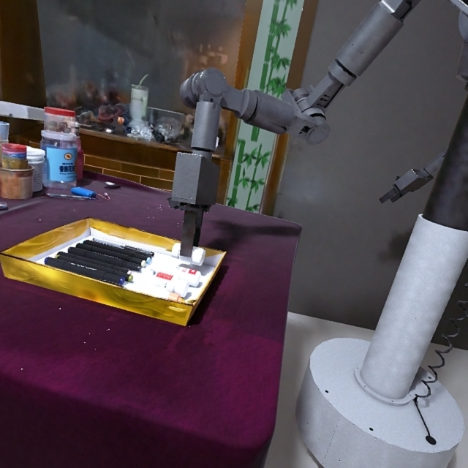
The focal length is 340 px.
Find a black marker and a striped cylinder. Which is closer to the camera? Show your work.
Black marker: pixel (86, 264), depth ≈ 61.0 cm
Striped cylinder: pixel (12, 155), depth ≈ 86.2 cm
Comparison: 61.0 < 86.2
Closer: black marker
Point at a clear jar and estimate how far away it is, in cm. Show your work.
Position in the image: (50, 122)
Edges: (57, 134), (60, 115)
Size in the image = √((60 − 57)² + (134 − 115)²) = 19 px
Physical size ≈ 5.4 cm
Depth = focal length × physical size ÷ size in the image = 340 × 5.4 ÷ 19 = 96.6 cm
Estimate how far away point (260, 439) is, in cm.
36.0
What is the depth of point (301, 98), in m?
0.848
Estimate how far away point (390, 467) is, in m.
0.981
